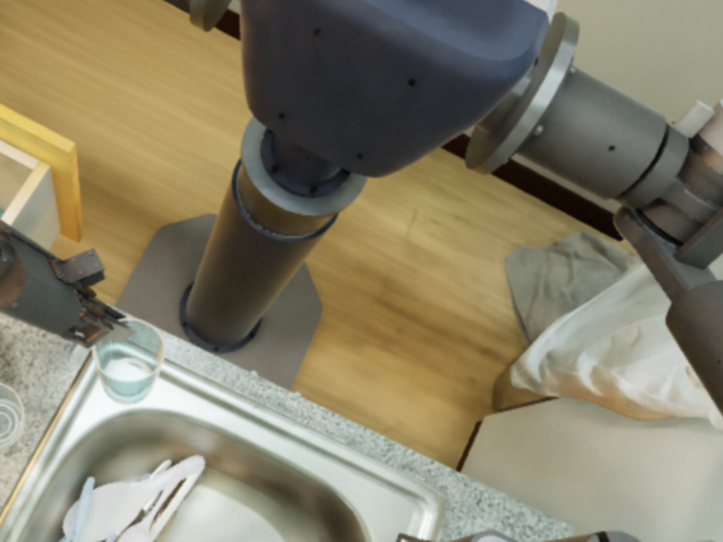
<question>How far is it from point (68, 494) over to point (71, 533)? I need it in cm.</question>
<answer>5.2 centimetres.</answer>
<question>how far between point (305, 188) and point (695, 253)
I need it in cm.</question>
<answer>47.3 centimetres.</answer>
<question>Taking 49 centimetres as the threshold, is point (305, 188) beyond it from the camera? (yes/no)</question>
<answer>Yes.</answer>
